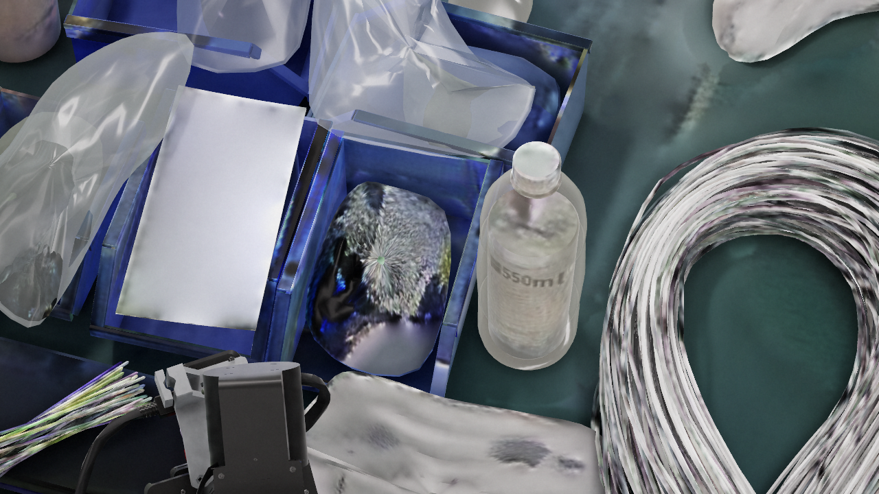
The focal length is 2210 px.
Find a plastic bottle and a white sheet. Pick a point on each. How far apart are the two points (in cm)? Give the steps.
Plastic bottle: at (534, 265), depth ≈ 143.1 cm
White sheet: at (200, 164), depth ≈ 154.8 cm
Gap in the image plane ≈ 23.9 cm
Depth gap = 154.8 - 143.1 = 11.7 cm
Distance = √(gap in the image plane² + depth gap²) = √(23.9² + 11.7²) = 26.6 cm
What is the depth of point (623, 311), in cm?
153.6
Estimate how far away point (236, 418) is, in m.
1.233
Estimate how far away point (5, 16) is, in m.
1.650
